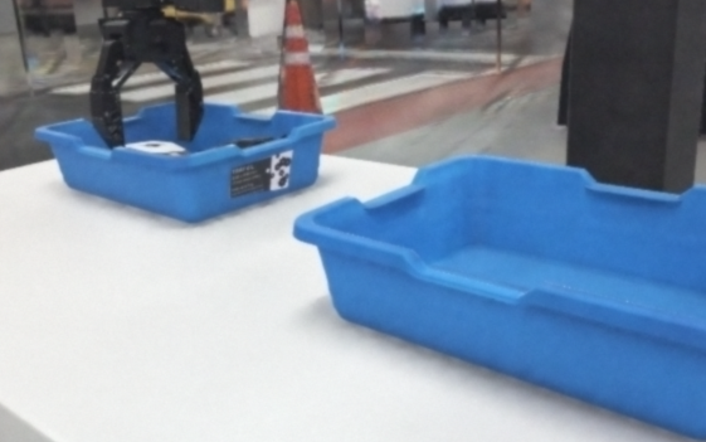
Find out if the blue bin at <510, 242> is farther than 1000 mm from the camera
Options: No | Yes
No
How much farther than the spot at <476, 253> is the spot at <49, 170> from the camera?
Options: 132 mm | 403 mm | 231 mm | 704 mm
403 mm
How far from the camera would you say the spot at <534, 331> is?
Options: 998 mm | 456 mm
456 mm
From where the camera is, is the spot at <160, 362> the more distant one compared to the spot at <689, 398>?
Options: Yes | No
Yes
What's the depth of the spot at <316, 277> in this frame?
Options: 1289 mm | 2483 mm | 669 mm | 4784 mm
669 mm
Check: the spot at <195, 90> nearer than 420 mm to camera?
Options: No | Yes
No
Compute the norm of the vector from the spot at <316, 277> to the spot at <49, 170>.
Options: 373 mm | 595 mm
595 mm
